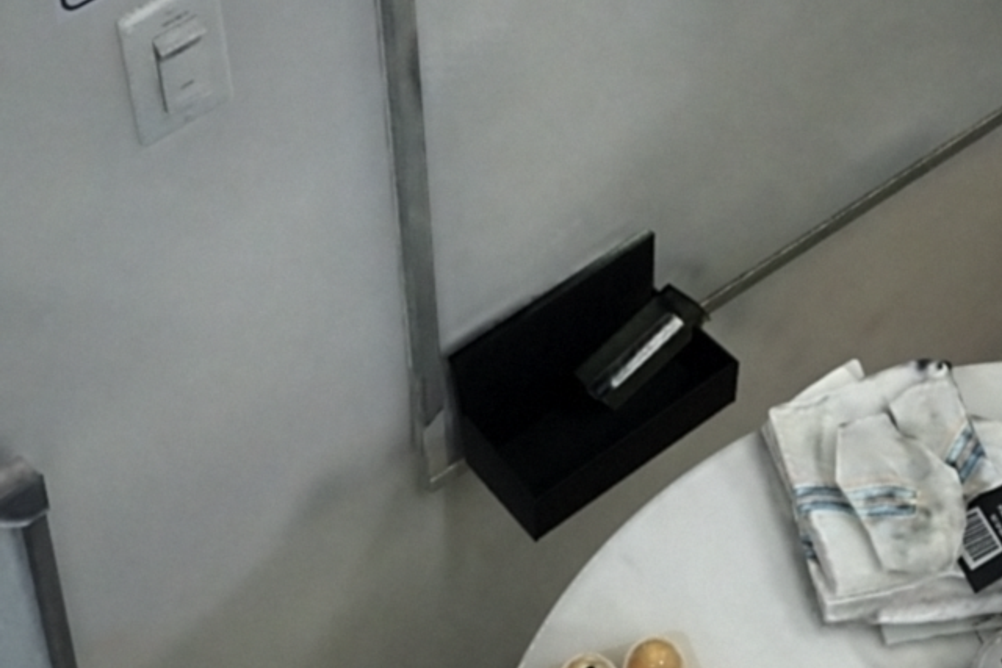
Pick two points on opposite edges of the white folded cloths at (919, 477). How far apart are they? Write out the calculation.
Real size ≈ 15.3 cm
Opposite edges: (883, 413), (982, 589)
Size in pixels = √((982 − 883)² + (589 − 413)²) = 202 px
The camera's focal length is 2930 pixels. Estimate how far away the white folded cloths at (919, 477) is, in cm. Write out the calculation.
Distance = focal length × real size / size in pixels = 2930 × 15.3 / 202 = 221.9 cm
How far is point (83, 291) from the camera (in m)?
1.917
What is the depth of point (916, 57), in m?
2.444
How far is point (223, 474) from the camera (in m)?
2.195
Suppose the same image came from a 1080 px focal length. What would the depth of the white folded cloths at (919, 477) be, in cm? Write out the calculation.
Distance = focal length × real size / size in pixels = 1080 × 15.3 / 202 = 81.8 cm
